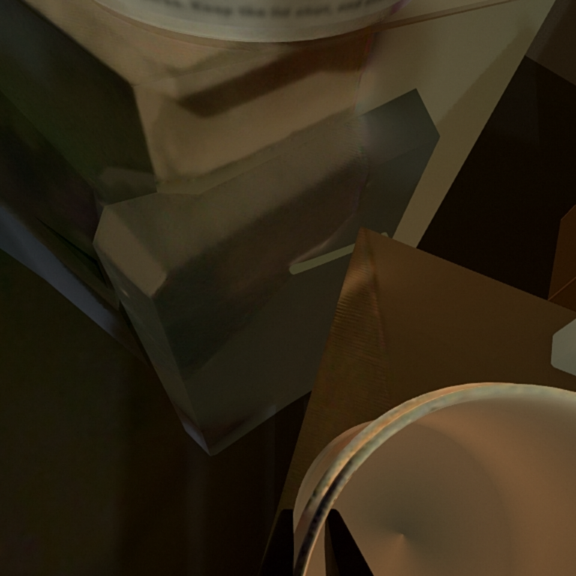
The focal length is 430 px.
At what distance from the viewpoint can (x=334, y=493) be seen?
10.1 centimetres

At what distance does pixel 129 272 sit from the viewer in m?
0.316

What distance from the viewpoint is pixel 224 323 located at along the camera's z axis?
1.328ft

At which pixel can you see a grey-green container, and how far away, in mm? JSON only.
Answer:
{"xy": [256, 256], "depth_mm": 346}

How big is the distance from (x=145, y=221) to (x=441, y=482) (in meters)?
0.254

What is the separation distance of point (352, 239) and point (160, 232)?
0.202m

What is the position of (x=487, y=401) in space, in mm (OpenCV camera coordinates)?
(57, 33, 124)

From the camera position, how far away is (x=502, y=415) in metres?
0.146

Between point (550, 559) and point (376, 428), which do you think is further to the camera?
point (550, 559)

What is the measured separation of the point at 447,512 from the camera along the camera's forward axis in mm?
214

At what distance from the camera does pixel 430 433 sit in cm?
22.6

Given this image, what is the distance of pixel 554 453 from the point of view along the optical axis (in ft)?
0.498

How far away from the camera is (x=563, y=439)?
0.139m

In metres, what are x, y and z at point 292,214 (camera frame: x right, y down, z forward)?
(0.003, -0.057, 0.330)

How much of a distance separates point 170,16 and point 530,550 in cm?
33.6

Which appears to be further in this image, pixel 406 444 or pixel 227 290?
pixel 227 290
